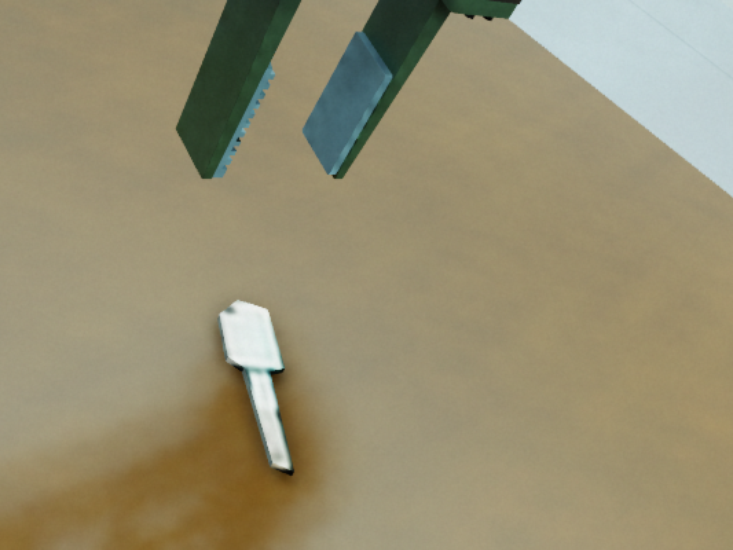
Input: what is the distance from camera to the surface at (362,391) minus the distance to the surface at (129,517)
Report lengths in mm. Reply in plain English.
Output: The distance from the camera to the surface at (362,391) exceeds that to the surface at (129,517) by 96 mm.
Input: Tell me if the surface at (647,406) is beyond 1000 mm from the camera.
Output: nope
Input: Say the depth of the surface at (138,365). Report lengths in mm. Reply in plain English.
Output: The camera sees the surface at (138,365) at a depth of 501 mm.
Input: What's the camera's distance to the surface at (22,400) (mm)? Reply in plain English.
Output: The distance from the camera to the surface at (22,400) is 465 mm.
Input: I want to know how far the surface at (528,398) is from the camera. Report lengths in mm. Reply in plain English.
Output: The depth at the surface at (528,398) is 585 mm.
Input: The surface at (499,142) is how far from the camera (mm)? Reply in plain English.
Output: The distance between the lens and the surface at (499,142) is 750 mm.
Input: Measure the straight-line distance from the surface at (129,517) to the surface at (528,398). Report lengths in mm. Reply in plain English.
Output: The estimated distance from the surface at (528,398) to the surface at (129,517) is 213 mm.
